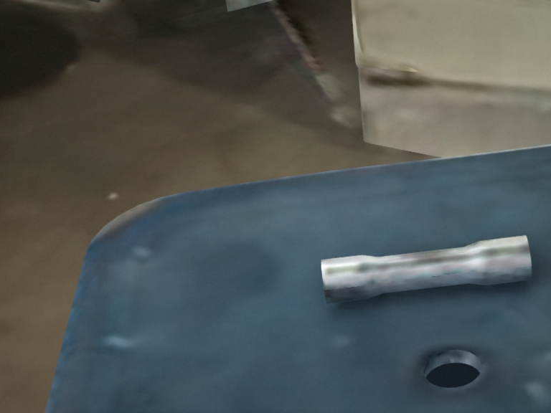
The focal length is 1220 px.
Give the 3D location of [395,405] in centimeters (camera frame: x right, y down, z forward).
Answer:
(3.8, 6.2, 38.3)

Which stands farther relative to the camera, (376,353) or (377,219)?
(377,219)

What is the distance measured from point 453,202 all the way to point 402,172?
0.030m

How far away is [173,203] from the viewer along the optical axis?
50.0 cm

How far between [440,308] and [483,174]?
8.4 centimetres

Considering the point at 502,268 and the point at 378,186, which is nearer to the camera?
the point at 502,268

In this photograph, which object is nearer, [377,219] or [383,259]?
[383,259]

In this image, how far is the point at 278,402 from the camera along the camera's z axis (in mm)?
393

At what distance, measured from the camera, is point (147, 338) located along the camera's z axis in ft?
1.409

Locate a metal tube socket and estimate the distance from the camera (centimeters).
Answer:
(359, 271), 41.7 centimeters

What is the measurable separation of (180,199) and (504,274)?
5.86 inches

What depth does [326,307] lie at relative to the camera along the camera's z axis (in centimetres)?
43.1

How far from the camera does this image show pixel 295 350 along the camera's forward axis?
0.413 m

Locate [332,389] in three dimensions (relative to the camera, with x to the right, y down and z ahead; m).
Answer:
(0.018, 0.059, 0.394)

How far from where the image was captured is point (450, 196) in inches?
18.79

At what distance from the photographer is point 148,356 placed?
42.1 centimetres

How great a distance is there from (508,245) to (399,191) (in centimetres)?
7.9

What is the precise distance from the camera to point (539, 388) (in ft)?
1.243
